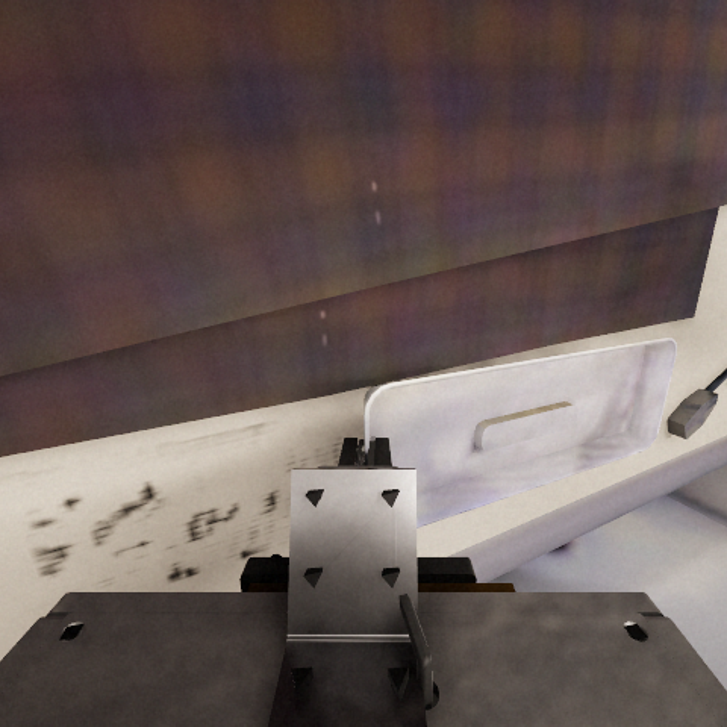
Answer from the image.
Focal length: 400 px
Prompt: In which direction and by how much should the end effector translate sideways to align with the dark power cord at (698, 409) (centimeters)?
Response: right 34.8cm

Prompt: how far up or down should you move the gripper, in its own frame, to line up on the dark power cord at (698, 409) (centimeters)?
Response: down 6.9cm

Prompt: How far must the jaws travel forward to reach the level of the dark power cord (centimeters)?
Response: approximately 22.3cm

